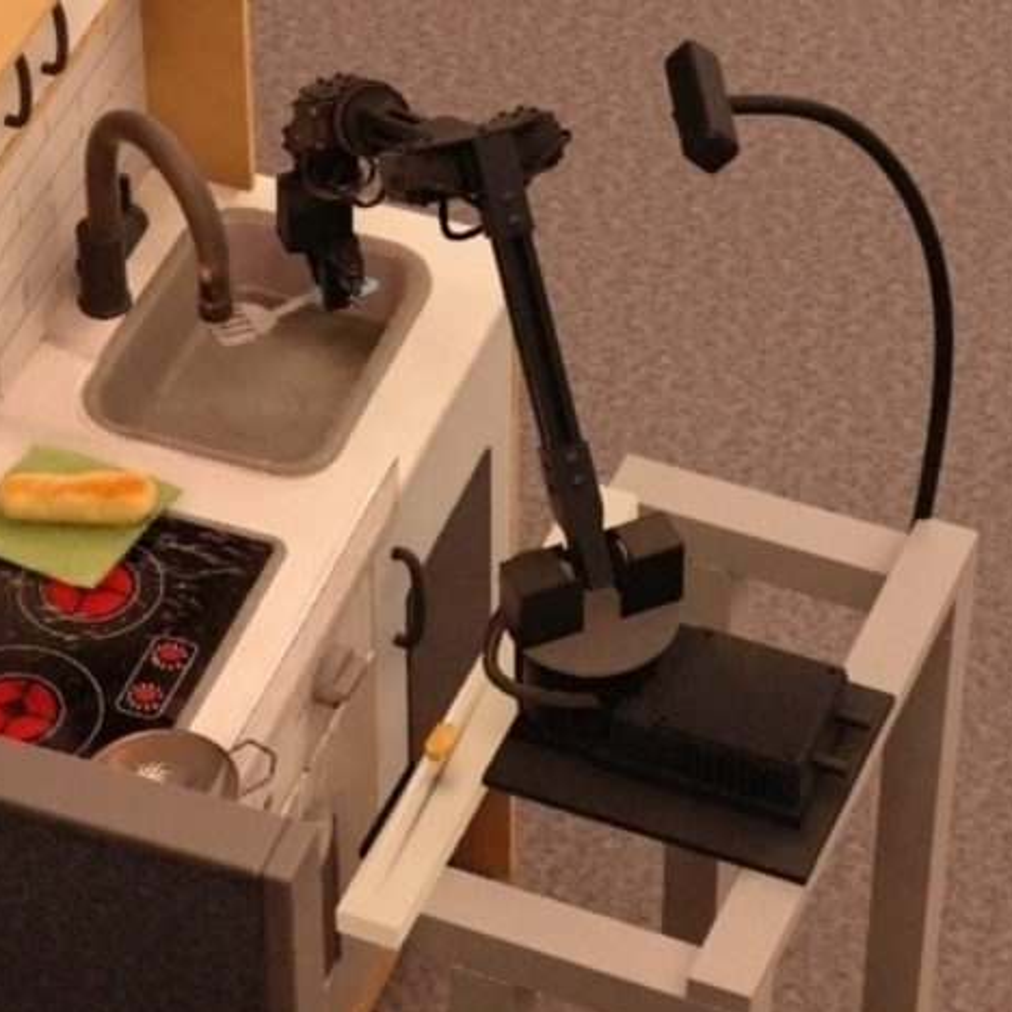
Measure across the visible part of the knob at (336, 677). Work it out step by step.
Real size ≈ 4.2 cm
Edges: (320, 704), (354, 649)
Size in pixels = √((354 − 320)² + (704 − 649)²) = 65 px
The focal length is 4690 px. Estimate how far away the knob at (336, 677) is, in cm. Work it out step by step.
Distance from the camera = focal length × real size ÷ size in pixels = 4690 × 4.2 ÷ 65 = 303.0 cm
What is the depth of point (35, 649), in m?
2.93
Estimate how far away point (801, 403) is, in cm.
401.8
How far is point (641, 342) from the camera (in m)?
4.08
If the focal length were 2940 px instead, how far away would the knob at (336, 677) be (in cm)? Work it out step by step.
Distance from the camera = focal length × real size ÷ size in pixels = 2940 × 4.2 ÷ 65 = 190.0 cm
